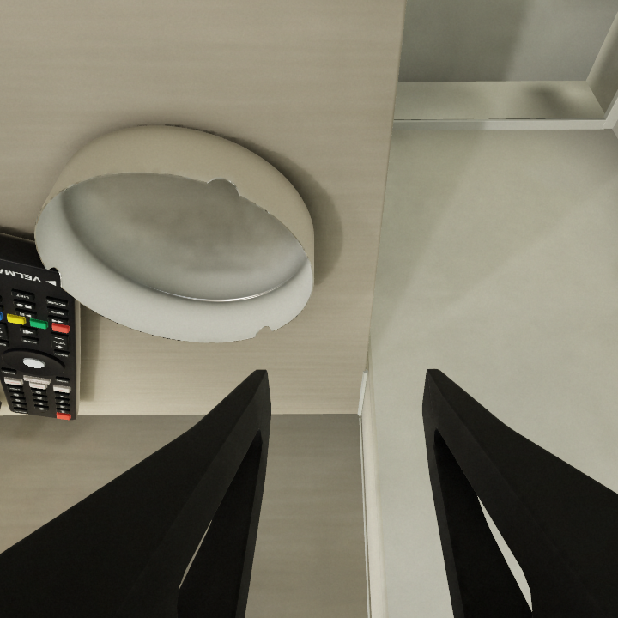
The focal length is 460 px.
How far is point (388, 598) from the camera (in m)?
0.260
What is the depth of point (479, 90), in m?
0.528
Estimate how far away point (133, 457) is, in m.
0.390
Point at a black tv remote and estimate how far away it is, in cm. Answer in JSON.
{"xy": [37, 340], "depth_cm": 26.2}
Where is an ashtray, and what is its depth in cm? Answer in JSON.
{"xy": [206, 258], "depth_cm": 23.2}
